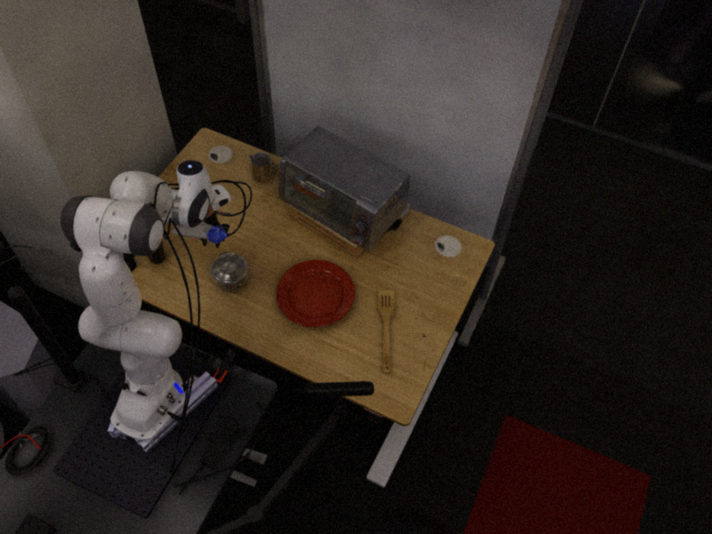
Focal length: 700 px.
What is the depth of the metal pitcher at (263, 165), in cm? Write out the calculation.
Physical span ≈ 10.5 cm
Opposite edges: (262, 153), (266, 182)
Span in the image = √((266 − 262)² + (182 − 153)²) = 29 px
Distance from the camera = focal length × physical span ÷ span in the image = 700 × 10.5 ÷ 29 = 253.4 cm
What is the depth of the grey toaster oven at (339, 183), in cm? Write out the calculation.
Physical span ≈ 43.1 cm
Opposite edges: (287, 153), (398, 219)
Span in the image = √((398 − 287)² + (219 − 153)²) = 129 px
Distance from the camera = focal length × physical span ÷ span in the image = 700 × 43.1 ÷ 129 = 233.9 cm
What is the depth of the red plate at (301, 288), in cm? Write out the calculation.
Physical span ≈ 25.6 cm
Opposite edges: (276, 293), (355, 293)
Span in the image = 355 − 276 = 79 px
Distance from the camera = focal length × physical span ÷ span in the image = 700 × 25.6 ÷ 79 = 226.8 cm
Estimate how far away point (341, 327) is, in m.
2.226
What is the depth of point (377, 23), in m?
2.226
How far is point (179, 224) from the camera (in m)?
1.893
